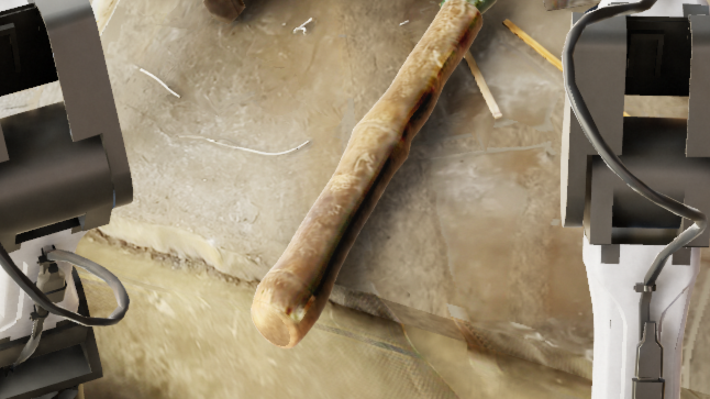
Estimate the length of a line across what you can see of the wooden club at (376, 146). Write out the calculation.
Physical span ~ 4.1 cm
Edge pixels: (352, 131), (403, 162)
Span in pixels = sqrt((403 - 352)**2 + (162 - 131)**2) = 60 px
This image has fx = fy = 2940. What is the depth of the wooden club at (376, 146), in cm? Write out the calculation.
Distance = focal length * physical span / span in pixels = 2940 * 4.1 / 60 = 200.9 cm
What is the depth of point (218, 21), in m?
2.14
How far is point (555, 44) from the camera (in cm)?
213.9
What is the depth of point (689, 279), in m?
1.62
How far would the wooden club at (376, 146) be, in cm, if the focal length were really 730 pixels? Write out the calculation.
Distance = focal length * physical span / span in pixels = 730 * 4.1 / 60 = 49.9 cm
